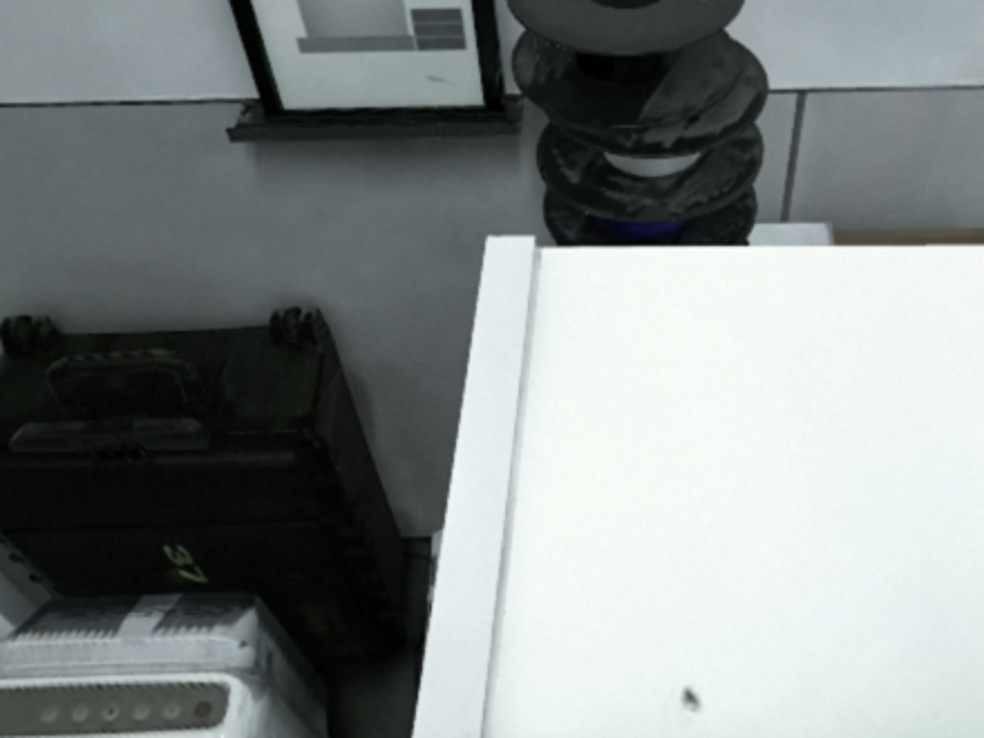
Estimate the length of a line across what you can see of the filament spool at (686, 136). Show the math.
Physical size ≈ 19.2 cm
Edges: (555, 189), (764, 106)
Apparent size = sqrt((764 - 555)^2 + (189 - 106)^2) = 225 px
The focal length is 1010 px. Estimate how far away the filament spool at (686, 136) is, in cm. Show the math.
Depth = focal length * physical size / apparent size = 1010 * 19.2 / 225 = 86.2 cm
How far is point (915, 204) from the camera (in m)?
1.240
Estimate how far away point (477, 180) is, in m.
1.214
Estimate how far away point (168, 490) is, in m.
1.315
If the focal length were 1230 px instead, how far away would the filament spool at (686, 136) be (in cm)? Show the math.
Depth = focal length * physical size / apparent size = 1230 * 19.2 / 225 = 105.0 cm
